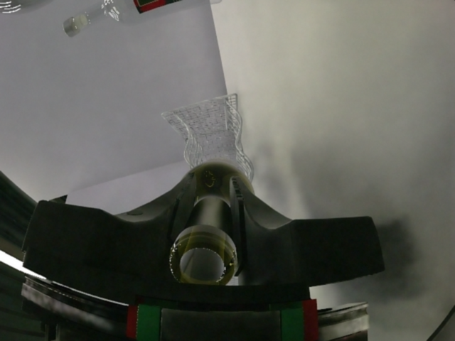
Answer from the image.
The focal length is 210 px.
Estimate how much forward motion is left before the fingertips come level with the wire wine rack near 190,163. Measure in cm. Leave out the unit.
13.9
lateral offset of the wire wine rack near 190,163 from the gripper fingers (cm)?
left 5.9
